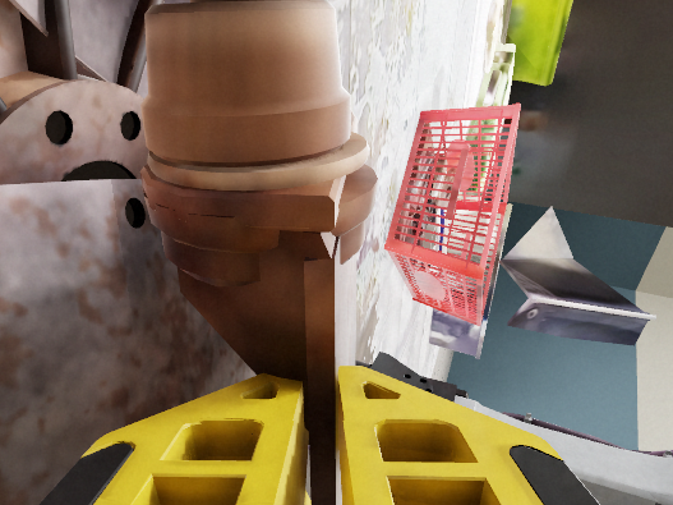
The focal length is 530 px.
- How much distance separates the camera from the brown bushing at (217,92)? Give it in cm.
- 7.1 cm
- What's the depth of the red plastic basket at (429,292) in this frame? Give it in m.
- 0.969 m
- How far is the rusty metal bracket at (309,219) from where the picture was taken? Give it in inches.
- 2.9 in
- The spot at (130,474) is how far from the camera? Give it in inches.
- 2.4 in
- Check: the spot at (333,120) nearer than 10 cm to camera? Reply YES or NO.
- YES
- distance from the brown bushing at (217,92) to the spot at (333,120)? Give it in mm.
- 18 mm
